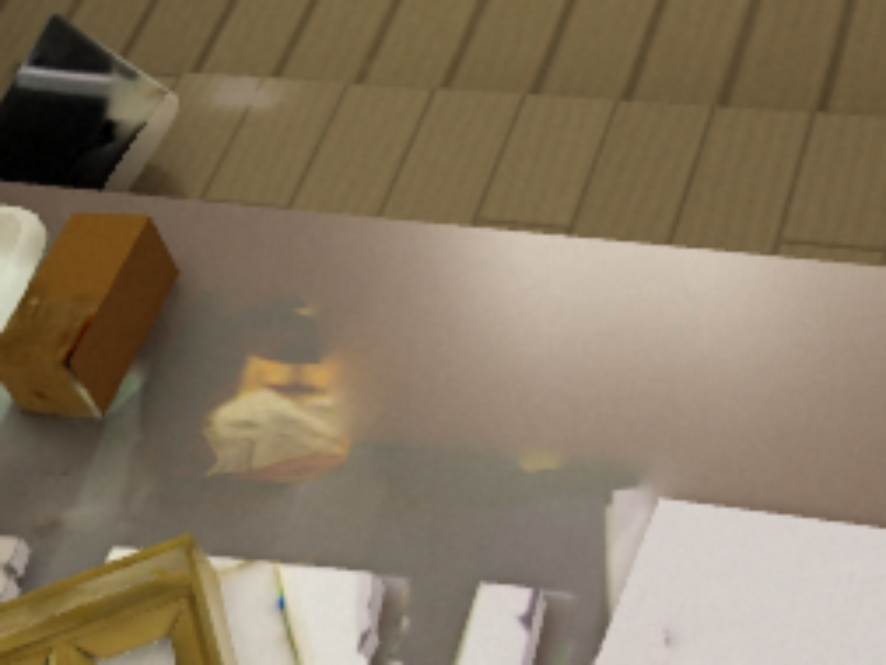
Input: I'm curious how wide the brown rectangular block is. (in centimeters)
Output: 11 cm.
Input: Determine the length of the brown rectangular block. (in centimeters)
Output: 20 cm.
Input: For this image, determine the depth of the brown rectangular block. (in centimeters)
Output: 170 cm.
